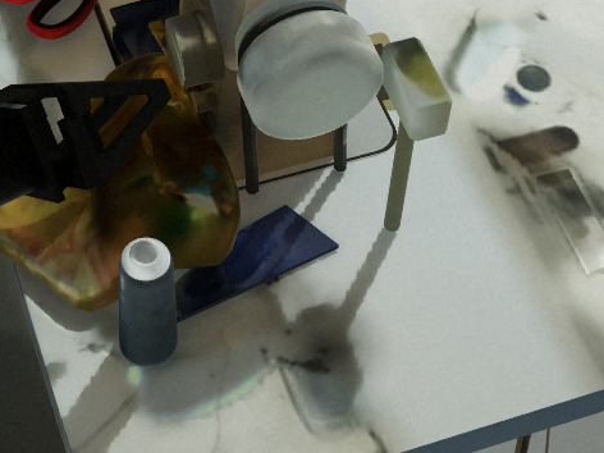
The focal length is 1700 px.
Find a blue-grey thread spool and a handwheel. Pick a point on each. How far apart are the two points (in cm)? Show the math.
Blue-grey thread spool: pixel (140, 343), depth ≈ 113.5 cm
Handwheel: pixel (323, 72), depth ≈ 107.7 cm
Difference in the image plane ≈ 21.5 cm
Depth difference = 113.5 - 107.7 = 5.8 cm
Total distance = √(difference in the image plane² + depth difference²) = √(21.5² + 5.8²) = 22.3 cm
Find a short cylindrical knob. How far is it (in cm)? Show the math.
Location: (193, 45)
Edges: (186, 14), (203, 83)
Size in the image = √((203 - 186)² + (83 - 14)²) = 71 px
Real size ≈ 4.8 cm
Distance = focal length · real size / size in the image = 1700 · 4.8 / 71 = 114.9 cm
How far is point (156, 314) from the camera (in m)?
1.109
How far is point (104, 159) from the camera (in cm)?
106.9
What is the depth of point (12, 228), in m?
1.209
